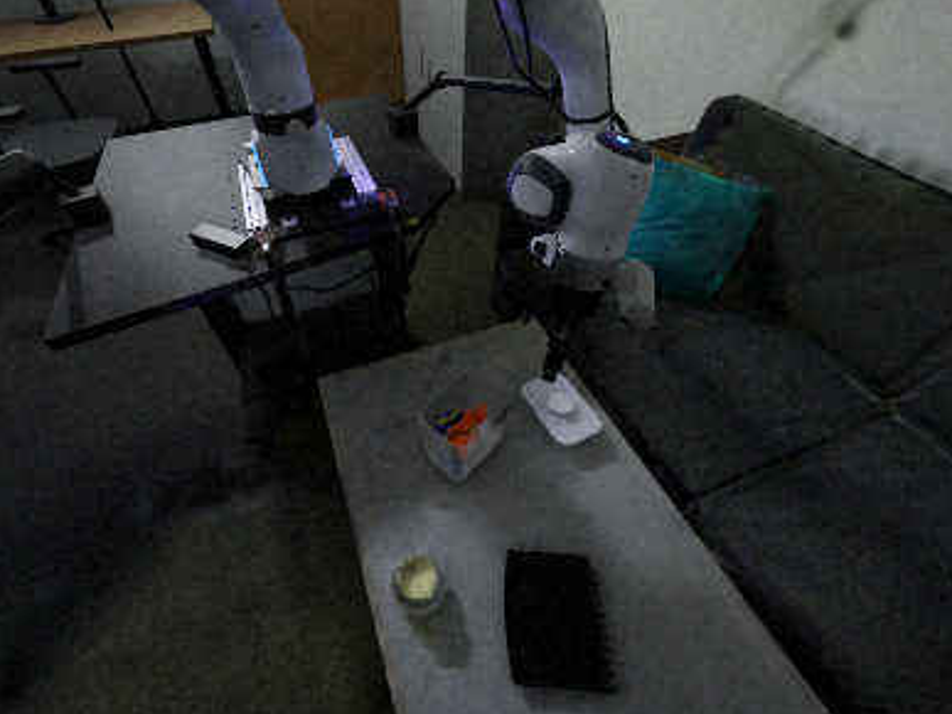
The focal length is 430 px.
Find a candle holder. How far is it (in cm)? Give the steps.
Position in the image: (419, 587)
Edges: (393, 584), (445, 584)
Size in the image = 445 - 393 = 52 px
Actual size ≈ 7.8 cm
Distance = focal length * actual size / size in the image = 430 * 7.8 / 52 = 64.5 cm
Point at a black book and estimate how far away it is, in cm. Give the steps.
Position in the image: (547, 604)
Edges: (504, 621), (599, 621)
Size in the image = 599 - 504 = 95 px
Actual size ≈ 14.1 cm
Distance = focal length * actual size / size in the image = 430 * 14.1 / 95 = 63.8 cm
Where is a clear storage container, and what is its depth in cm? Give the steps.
Position in the image: (473, 387)
Edges: (428, 456), (503, 381)
Size in the image = sqrt((503 - 428)^2 + (456 - 381)^2) = 106 px
Actual size ≈ 19.8 cm
Distance = focal length * actual size / size in the image = 430 * 19.8 / 106 = 80.3 cm
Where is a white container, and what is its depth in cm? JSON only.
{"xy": [559, 402], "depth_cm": 85.6}
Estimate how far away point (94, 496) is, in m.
1.276
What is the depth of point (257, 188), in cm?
81.4
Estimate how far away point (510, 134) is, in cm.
210.0
